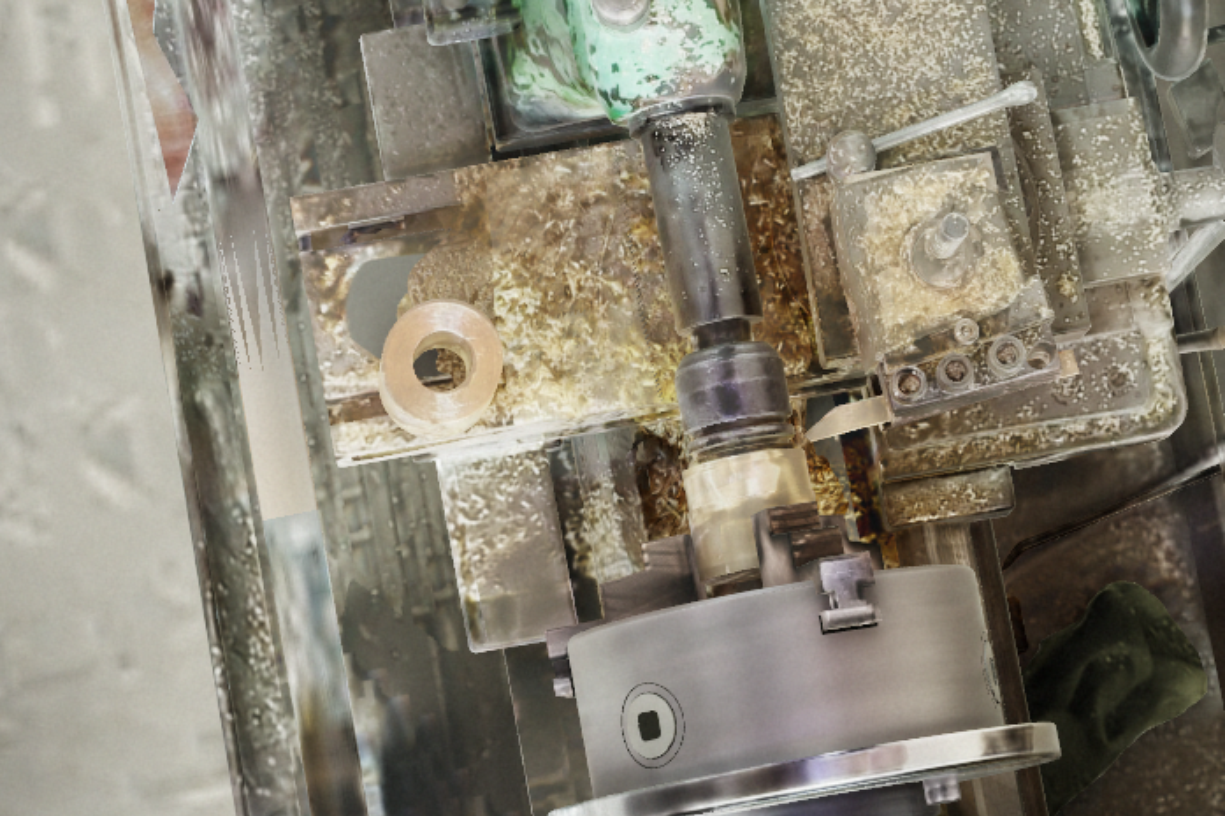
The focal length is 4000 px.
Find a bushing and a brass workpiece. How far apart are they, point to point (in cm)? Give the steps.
Bushing: pixel (415, 414), depth ~ 167.6 cm
Brass workpiece: pixel (777, 480), depth ~ 162.3 cm
Offset across the image ~ 15.1 cm
Depth offset = 167.6 - 162.3 = 5.3 cm
Distance = sqrt(offset across the image**2 + depth offset**2) = sqrt(15.1**2 + 5.3**2) = 16.0 cm
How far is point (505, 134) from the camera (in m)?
1.753
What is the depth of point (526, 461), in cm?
176.1
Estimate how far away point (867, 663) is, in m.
1.556
